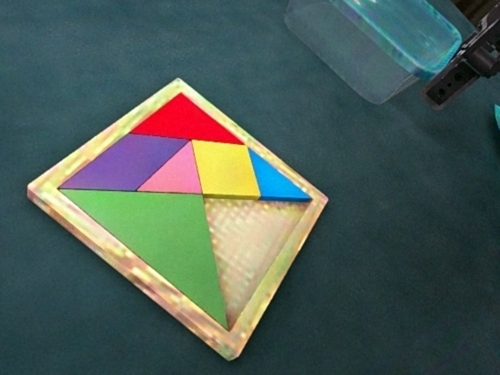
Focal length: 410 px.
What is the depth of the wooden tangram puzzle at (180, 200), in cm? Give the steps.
True span ≈ 11.8 cm
Edges: (99, 133), (281, 282)
Span in pixels = √((281 − 99)² + (282 − 133)²) = 235 px
Distance = focal length × true span ÷ span in pixels = 410 × 11.8 ÷ 235 = 20.6 cm
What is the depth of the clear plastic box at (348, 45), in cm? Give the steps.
True span ≈ 4.1 cm
Edges: (330, 68), (362, 30)
Span in pixels = √((362 − 330)² + (68 − 30)²) = 50 px
Distance = focal length × true span ÷ span in pixels = 410 × 4.1 ÷ 50 = 33.6 cm
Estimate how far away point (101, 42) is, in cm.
25.0
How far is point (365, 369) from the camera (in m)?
0.206
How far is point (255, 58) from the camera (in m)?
0.307
